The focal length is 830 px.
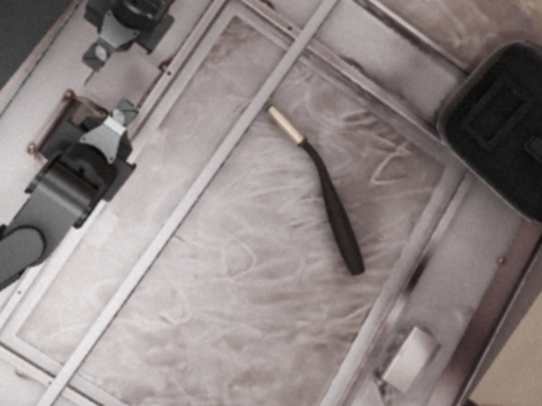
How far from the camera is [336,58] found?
4.295 ft

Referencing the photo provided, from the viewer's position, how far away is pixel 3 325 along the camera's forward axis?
1239 mm

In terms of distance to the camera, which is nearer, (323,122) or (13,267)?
(13,267)

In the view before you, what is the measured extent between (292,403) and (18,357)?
0.44 metres

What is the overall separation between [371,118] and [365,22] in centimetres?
15.5

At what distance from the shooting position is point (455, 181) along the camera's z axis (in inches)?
54.23

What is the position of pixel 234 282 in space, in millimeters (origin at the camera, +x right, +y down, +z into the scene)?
(-59, 125, 1322)

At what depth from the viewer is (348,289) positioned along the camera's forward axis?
136.0 cm

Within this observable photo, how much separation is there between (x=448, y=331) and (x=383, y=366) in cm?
12.4

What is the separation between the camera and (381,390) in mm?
1377

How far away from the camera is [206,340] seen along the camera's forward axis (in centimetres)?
132.1

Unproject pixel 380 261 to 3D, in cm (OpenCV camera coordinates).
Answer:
(17.8, 9.5, 136.7)

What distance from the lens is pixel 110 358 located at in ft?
4.24

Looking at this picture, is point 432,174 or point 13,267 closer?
point 13,267

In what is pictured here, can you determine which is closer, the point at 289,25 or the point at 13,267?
the point at 13,267

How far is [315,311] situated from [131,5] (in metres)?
0.60

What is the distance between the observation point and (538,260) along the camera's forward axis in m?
1.42
